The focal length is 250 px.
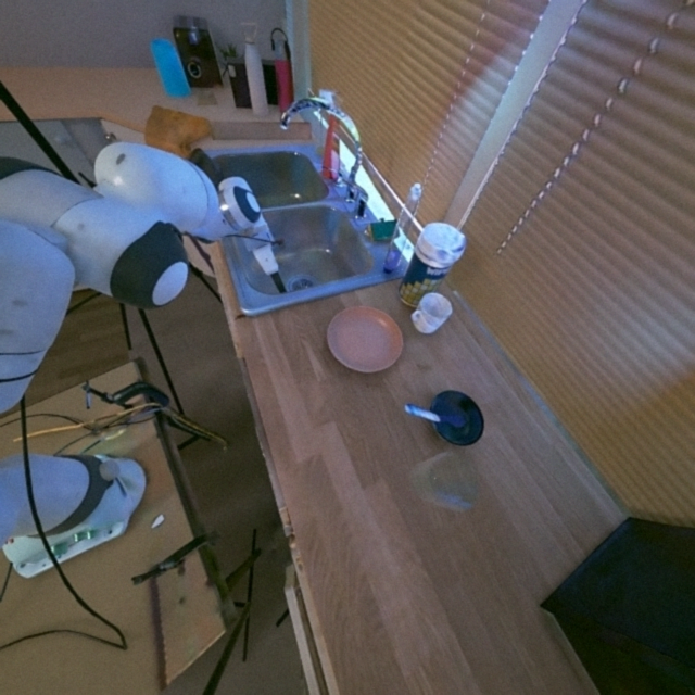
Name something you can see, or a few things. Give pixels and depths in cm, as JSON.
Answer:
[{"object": "faucet spout", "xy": [312, 101], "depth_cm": 67.5}, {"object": "pinkish orange plate", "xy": [380, 344], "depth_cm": 65.9}, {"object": "clear drinking glass", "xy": [455, 471], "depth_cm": 45.2}, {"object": "dark bowl", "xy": [469, 437], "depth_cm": 54.9}, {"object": "black upright box", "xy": [200, 70], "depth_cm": 124.8}]

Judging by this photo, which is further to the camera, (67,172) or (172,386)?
(172,386)

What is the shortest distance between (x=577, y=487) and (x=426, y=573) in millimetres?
387

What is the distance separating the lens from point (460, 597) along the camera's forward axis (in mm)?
434

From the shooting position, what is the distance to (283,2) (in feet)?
4.455

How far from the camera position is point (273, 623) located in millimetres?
1080

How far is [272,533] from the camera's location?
4.030 feet

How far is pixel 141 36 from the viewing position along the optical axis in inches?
49.84

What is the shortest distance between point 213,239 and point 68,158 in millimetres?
1267

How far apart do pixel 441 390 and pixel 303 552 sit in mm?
440

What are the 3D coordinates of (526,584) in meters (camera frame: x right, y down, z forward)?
(0.324, 0.430, 0.452)

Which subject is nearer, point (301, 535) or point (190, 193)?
point (190, 193)

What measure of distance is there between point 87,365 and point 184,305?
0.642 meters

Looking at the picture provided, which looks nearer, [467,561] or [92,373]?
[467,561]

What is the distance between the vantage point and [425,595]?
430 millimetres

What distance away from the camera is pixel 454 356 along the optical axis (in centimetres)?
67.2

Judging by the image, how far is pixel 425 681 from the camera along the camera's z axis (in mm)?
382

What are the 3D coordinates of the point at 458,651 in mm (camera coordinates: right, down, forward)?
(179, 489, 402)
